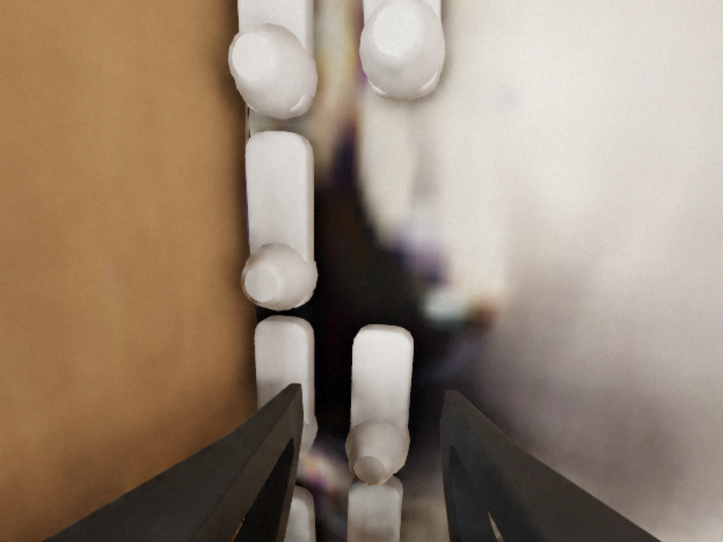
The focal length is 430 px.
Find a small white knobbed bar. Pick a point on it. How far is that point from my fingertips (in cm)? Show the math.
Where the fingertips would meet: at (372, 405), depth ≈ 11.8 cm
Small white knobbed bar: at (386, 383), depth ≈ 12.2 cm
Ahead = object depth − fingertip depth = 12.2 − 11.8 = 0.4 cm
Right of the fingertips ≈ 0.4 cm
Down from the fingertips ≈ -0.5 cm
Straight-line distance = √(ahead² + right² + down²) = √(0.4² + 0.4² + (-0.5)²) = 0.8 cm
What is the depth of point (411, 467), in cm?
13.8
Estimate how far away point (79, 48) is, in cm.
6.9
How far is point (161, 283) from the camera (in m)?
0.094
